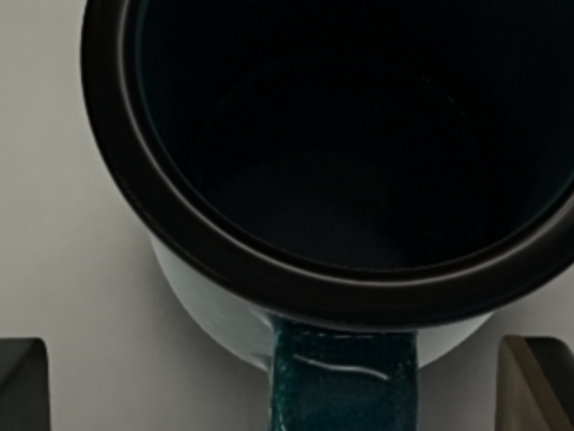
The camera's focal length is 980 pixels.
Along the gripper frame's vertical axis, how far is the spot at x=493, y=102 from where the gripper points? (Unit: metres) 0.021 m up
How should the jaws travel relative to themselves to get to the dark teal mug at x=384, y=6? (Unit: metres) 0.021 m to the right; 0.044 m up; 0.141 m forward
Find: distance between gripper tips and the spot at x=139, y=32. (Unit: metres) About 0.088 m
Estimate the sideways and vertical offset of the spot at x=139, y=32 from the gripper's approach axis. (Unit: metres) 0.027 m to the left; 0.040 m up
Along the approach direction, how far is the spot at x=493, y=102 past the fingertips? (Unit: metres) About 0.136 m
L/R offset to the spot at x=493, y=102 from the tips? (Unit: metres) 0.048 m to the right
